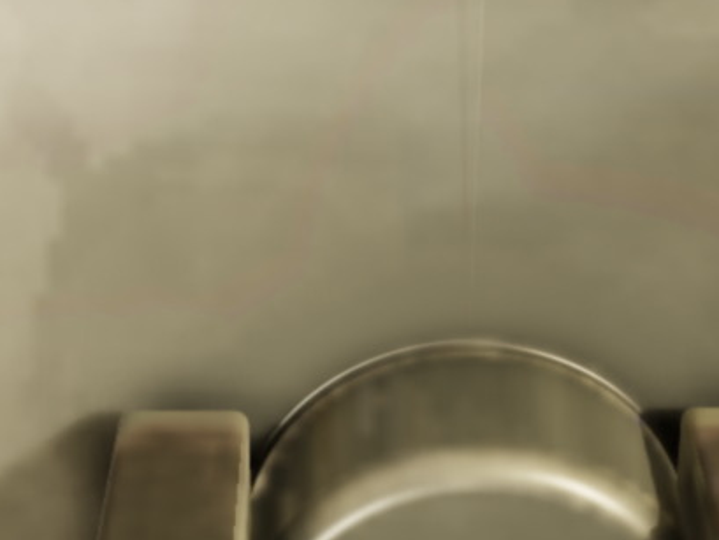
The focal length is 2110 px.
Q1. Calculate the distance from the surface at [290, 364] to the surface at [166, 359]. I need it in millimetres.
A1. About 7 mm.

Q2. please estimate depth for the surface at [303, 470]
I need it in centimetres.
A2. Around 11.6 cm.

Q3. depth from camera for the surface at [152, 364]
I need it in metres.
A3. The surface at [152, 364] sits about 0.120 m away.

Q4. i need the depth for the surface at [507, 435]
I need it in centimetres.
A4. I'd say 11.1 cm.

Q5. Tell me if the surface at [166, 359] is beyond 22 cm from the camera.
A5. No.

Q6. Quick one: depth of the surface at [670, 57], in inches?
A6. Approximately 4.4 in.

